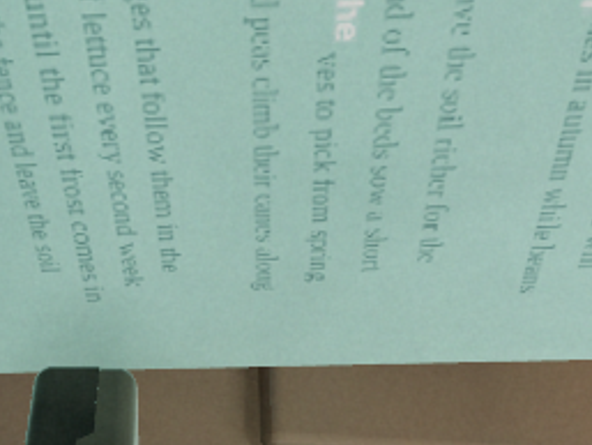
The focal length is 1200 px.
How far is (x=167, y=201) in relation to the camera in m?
0.131

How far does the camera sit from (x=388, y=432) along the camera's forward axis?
246 millimetres

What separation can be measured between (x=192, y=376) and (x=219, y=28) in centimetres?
14.5

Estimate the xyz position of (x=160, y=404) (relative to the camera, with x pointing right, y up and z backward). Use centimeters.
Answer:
(-2.8, -3.7, -24.3)

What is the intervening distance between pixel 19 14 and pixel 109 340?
5.3 centimetres

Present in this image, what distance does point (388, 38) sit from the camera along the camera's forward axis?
4.52 inches

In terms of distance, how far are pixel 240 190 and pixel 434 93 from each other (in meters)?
0.023

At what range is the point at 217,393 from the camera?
0.247 m

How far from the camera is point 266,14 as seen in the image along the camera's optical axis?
11.2cm

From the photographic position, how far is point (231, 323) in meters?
0.149

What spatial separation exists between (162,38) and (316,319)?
0.159 ft

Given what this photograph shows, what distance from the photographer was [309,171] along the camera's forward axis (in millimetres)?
128

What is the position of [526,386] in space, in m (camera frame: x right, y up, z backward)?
(0.048, -0.034, -0.258)

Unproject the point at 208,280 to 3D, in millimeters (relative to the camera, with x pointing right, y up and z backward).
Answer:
(-10, -7, -142)

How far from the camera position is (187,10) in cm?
11.1

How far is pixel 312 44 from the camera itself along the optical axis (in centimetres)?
11.5
